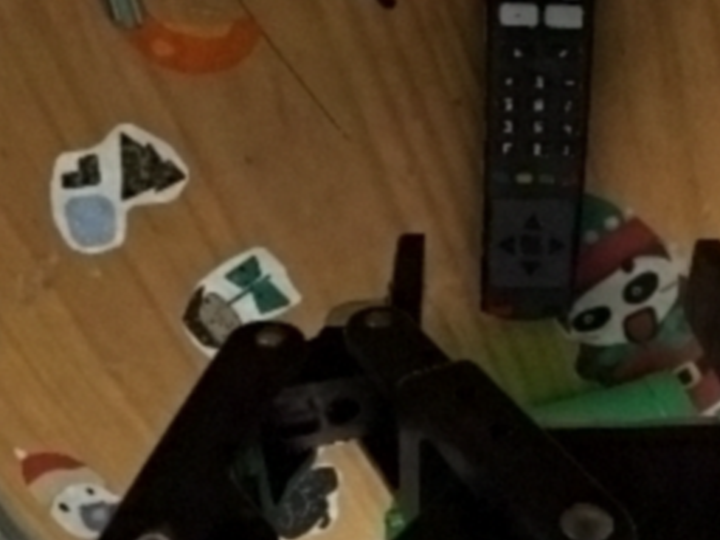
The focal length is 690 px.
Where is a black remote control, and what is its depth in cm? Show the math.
Position in the image: (541, 240)
Opposite edges: (484, 108), (590, 111)
Apparent size = √((590 − 484)² + (111 − 108)²) = 106 px
Actual size ≈ 3.7 cm
Depth = focal length × actual size / apparent size = 690 × 3.7 / 106 = 24.1 cm
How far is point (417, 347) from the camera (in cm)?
10.9
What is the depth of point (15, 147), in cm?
26.0
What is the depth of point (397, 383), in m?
0.100
